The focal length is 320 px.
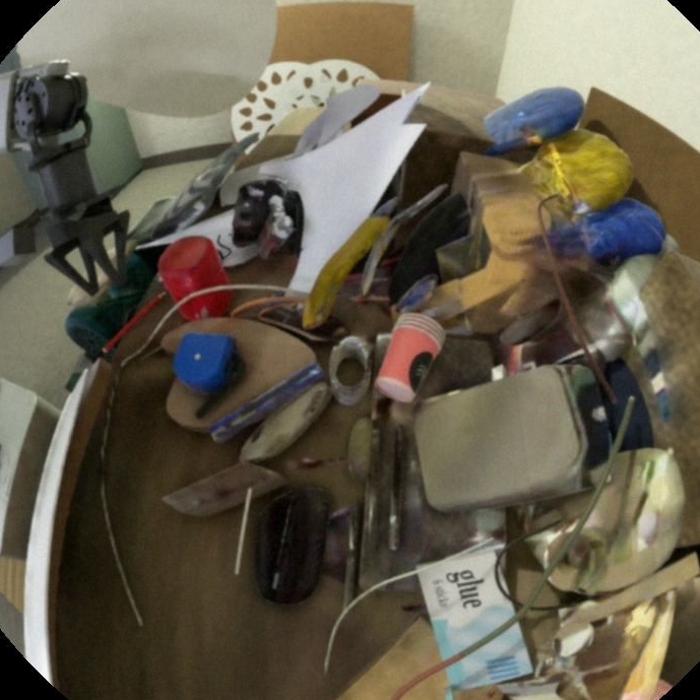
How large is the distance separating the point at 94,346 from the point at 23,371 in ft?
2.659

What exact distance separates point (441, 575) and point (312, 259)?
34.0cm

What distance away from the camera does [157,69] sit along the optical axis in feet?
1.687

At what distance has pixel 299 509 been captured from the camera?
0.823ft

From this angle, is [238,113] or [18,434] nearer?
[18,434]

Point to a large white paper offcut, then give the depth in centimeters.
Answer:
(347, 164), 36.0 centimeters

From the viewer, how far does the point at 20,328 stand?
1.009 m

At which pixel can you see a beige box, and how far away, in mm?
(472, 442), 249 mm

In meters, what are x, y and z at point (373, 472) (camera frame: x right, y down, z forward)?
(0.019, 0.104, 0.255)

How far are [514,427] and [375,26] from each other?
186.9 cm

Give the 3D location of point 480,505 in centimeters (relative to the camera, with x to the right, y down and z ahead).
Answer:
(10.4, 12.6, 22.1)

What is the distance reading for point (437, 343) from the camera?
0.287m

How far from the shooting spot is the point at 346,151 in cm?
37.0

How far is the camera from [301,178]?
42.7 centimetres

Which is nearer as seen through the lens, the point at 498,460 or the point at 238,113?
the point at 498,460

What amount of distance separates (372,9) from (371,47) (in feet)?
0.768

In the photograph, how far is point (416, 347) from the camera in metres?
0.277

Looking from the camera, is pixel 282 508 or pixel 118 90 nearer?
pixel 282 508

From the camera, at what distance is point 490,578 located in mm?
181
